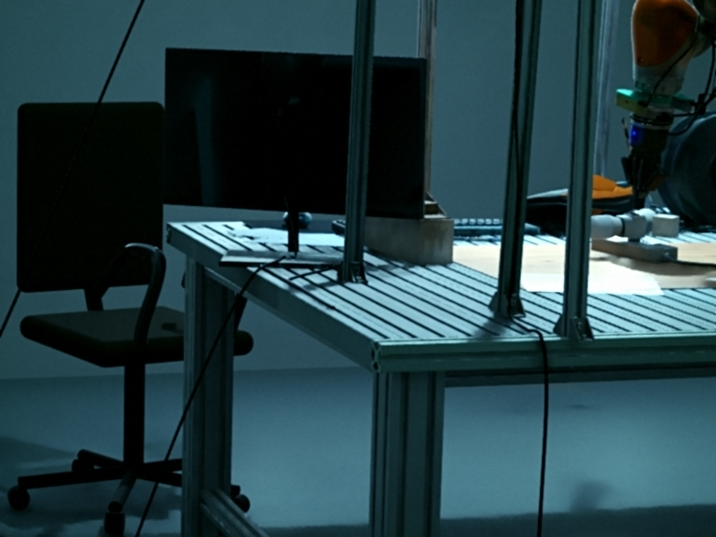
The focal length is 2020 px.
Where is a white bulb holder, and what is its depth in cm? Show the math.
Location: (637, 227)
Opposite edges: (631, 213), (631, 241)
Apparent size = 241 - 213 = 28 px
Real size ~ 5.9 cm
Distance = focal length * real size / apparent size = 2020 * 5.9 / 28 = 425.6 cm
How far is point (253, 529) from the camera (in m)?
4.109
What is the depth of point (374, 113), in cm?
390.2
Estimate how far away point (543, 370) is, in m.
3.264
